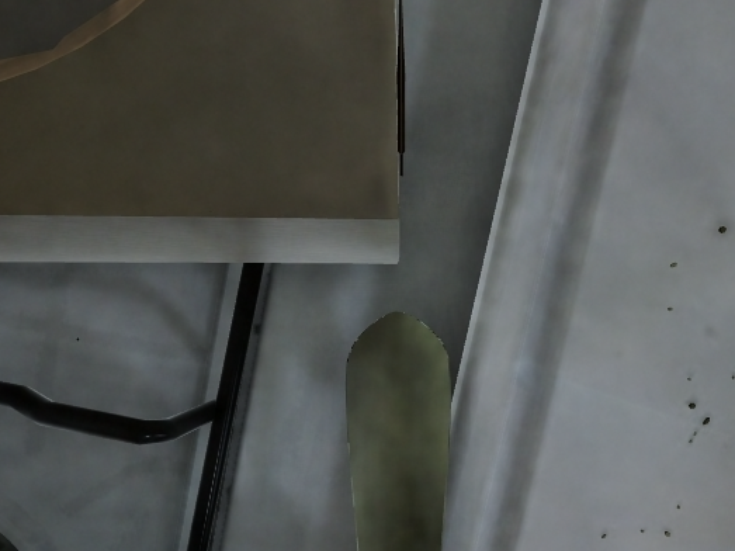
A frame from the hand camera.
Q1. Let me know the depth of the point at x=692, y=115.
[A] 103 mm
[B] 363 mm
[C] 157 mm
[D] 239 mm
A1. [A] 103 mm

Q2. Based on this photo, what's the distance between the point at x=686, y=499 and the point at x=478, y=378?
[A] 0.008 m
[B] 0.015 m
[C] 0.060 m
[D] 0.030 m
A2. [C] 0.060 m

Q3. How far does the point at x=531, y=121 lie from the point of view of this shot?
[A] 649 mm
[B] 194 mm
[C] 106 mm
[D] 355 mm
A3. [C] 106 mm

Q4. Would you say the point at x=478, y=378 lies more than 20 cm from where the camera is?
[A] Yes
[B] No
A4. [B] No

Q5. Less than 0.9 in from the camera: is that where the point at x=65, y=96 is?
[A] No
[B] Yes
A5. [A] No

